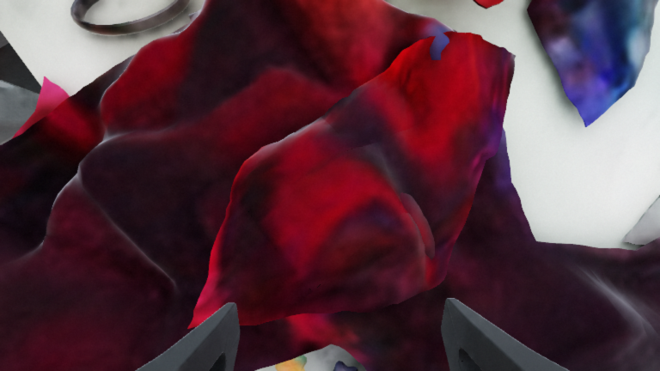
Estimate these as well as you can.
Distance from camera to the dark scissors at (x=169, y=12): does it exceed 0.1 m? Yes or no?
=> yes
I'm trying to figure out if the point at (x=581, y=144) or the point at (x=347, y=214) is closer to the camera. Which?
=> point at (x=347, y=214)
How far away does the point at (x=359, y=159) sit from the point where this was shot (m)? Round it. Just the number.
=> 0.16
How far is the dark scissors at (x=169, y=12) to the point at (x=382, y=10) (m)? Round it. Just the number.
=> 0.16
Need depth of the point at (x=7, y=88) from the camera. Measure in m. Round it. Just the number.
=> 0.64
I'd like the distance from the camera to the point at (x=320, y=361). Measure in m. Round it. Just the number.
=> 0.25
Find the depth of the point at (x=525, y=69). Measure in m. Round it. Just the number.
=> 0.26
